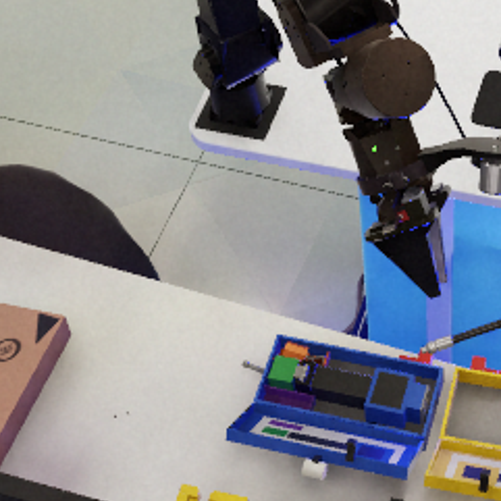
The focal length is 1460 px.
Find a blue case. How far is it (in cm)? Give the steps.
Pixel: (352, 433)
Endpoints: (253, 401), (432, 423)
Span in pixels = √((432 − 253)² + (423 − 401)²) = 180 px
Actual span ≈ 16.1 cm
Depth = focal length × actual span / span in pixels = 1460 × 16.1 / 180 = 130.6 cm
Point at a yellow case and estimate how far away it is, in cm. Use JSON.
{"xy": [493, 414], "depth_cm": 130.5}
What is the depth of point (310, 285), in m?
2.341
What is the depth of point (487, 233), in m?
1.729
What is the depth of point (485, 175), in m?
1.158
